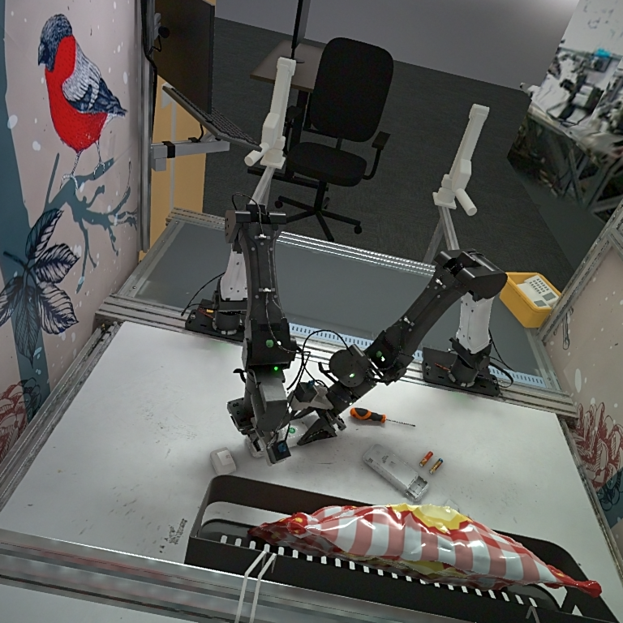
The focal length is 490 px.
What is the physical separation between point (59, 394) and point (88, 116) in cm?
57.6

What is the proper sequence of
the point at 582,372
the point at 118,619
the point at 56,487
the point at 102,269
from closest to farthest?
the point at 118,619
the point at 56,487
the point at 102,269
the point at 582,372

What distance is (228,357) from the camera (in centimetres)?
118.1

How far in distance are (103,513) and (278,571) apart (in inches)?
20.80

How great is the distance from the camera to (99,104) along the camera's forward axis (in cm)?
97.4

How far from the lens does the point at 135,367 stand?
110.1 cm

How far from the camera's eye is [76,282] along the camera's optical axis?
1064mm

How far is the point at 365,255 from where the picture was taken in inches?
66.43

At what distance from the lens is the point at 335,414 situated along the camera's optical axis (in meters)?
0.987

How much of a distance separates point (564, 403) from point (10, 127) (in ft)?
4.405

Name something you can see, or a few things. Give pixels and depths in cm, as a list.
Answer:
- storage tray (526, 310): 150.0 cm

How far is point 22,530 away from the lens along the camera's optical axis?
78.9 centimetres

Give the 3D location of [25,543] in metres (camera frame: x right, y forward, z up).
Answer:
(-0.228, 0.393, -0.184)

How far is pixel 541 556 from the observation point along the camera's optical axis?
0.547 meters

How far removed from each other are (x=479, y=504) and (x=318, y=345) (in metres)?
0.521

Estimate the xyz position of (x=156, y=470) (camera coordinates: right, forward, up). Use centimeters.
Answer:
(-28.8, 91.7, -29.4)

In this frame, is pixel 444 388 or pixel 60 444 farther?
pixel 444 388
